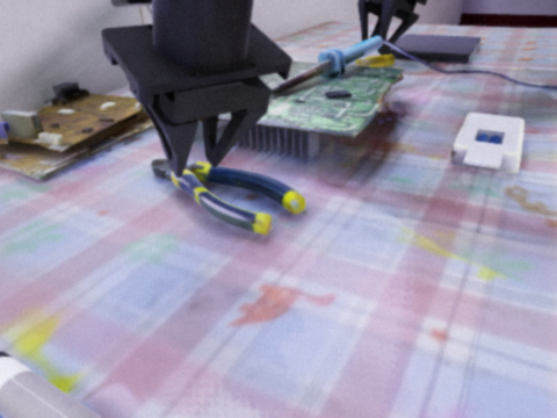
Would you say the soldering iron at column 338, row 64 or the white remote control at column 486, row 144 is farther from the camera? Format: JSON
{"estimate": "soldering iron"}
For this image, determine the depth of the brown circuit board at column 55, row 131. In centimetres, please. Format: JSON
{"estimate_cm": 44}
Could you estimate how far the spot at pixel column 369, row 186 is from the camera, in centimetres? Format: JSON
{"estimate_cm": 37}
